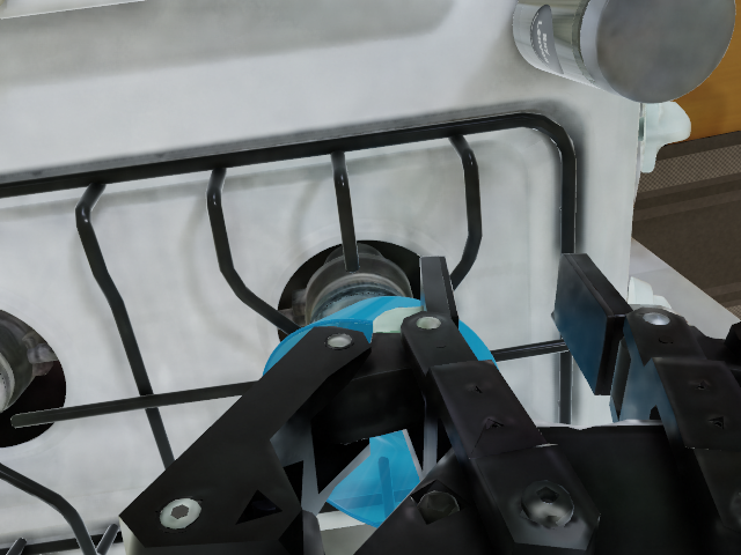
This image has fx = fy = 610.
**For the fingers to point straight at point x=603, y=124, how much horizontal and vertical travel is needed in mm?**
right by 75 mm, then up by 17 mm

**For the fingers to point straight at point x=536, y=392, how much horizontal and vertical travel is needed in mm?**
right by 66 mm, then down by 153 mm

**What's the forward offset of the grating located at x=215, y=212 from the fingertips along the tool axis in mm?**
around 101 mm

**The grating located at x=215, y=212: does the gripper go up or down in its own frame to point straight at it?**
down

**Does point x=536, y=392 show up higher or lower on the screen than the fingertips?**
lower

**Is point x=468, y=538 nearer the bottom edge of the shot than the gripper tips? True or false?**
true

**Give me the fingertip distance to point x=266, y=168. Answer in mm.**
around 176 mm

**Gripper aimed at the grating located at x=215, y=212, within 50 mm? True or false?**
false

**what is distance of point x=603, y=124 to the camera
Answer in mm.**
around 294 mm

